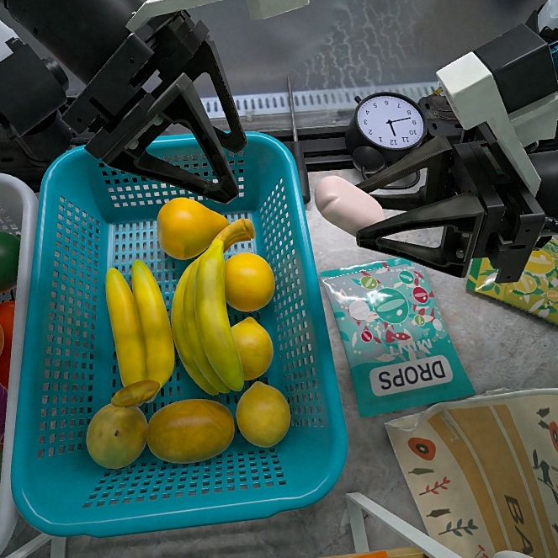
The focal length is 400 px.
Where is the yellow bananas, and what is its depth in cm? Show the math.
Position in the image: (144, 371)
Edge pixels: (112, 334), (171, 331)
Apparent size = sqrt((171 - 112)^2 + (334 - 331)^2) = 59 px
Real size ≈ 6.2 cm
Depth = focal length * real size / apparent size = 400 * 6.2 / 59 = 42.0 cm
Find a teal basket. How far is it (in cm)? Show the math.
Position in the image: (69, 486)
Edge pixels: (22, 347), (326, 322)
Apparent size = sqrt((326 - 22)^2 + (347 - 322)^2) = 305 px
Real size ≈ 26.7 cm
Depth = focal length * real size / apparent size = 400 * 26.7 / 305 = 35.0 cm
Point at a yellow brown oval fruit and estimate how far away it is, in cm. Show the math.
Position in the image: (211, 423)
Edge pixels: (147, 435), (233, 426)
Apparent size = sqrt((233 - 147)^2 + (435 - 426)^2) = 86 px
Real size ≈ 8.1 cm
Depth = focal length * real size / apparent size = 400 * 8.1 / 86 = 37.7 cm
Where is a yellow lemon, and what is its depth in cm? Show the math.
Position in the image: (256, 404)
Edge pixels: (243, 435), (283, 395)
Apparent size = sqrt((283 - 243)^2 + (435 - 395)^2) = 57 px
Real size ≈ 5.3 cm
Depth = focal length * real size / apparent size = 400 * 5.3 / 57 = 37.2 cm
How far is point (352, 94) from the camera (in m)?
0.596
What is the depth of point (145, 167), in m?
0.223
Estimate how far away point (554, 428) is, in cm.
23.2
